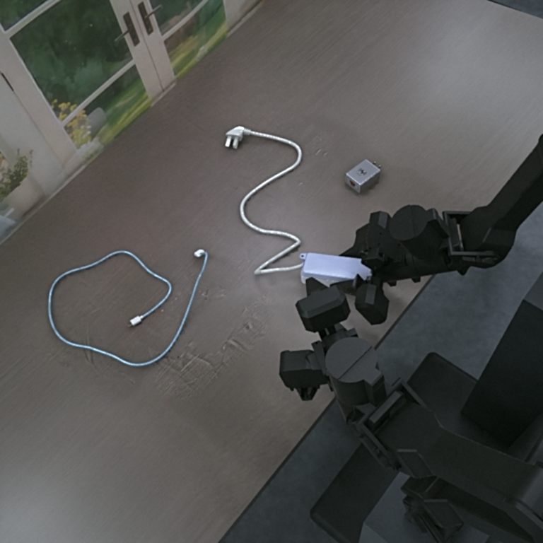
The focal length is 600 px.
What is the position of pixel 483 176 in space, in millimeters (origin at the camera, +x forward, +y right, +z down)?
(1119, 398, -178)

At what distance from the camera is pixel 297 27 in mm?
1392

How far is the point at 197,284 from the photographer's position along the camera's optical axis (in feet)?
3.300

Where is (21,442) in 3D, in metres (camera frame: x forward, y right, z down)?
(0.935, -0.391, 0.267)

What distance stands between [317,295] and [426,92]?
2.309ft

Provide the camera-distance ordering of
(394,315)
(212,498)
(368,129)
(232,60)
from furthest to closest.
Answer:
(232,60) > (368,129) > (394,315) > (212,498)

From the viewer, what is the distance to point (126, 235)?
112.5cm

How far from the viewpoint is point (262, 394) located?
938 millimetres

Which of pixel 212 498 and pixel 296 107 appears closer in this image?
pixel 212 498

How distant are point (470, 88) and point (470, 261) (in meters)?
0.567

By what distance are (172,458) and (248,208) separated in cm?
47.5

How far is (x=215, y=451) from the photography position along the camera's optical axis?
899 mm

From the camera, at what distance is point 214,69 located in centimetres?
134.4

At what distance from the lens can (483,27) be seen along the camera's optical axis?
4.370 feet

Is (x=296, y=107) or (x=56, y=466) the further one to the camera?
(x=296, y=107)

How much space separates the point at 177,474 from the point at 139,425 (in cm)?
10.0

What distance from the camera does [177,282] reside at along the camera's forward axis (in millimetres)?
1060
